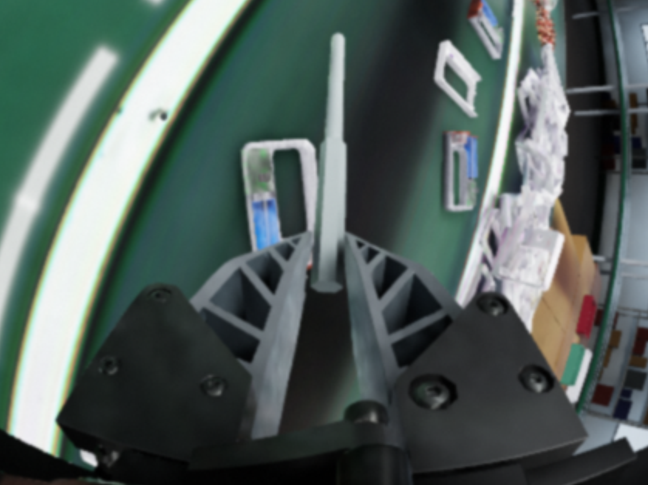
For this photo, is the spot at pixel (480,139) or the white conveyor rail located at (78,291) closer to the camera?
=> the white conveyor rail located at (78,291)
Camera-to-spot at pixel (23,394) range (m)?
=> 0.167 m
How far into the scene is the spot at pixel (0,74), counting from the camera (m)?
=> 0.137 m
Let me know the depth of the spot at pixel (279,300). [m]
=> 0.068 m
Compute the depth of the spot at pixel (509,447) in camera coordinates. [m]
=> 0.032 m
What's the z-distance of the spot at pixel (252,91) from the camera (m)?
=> 0.251 m
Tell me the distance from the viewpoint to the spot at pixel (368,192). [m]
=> 0.339 m
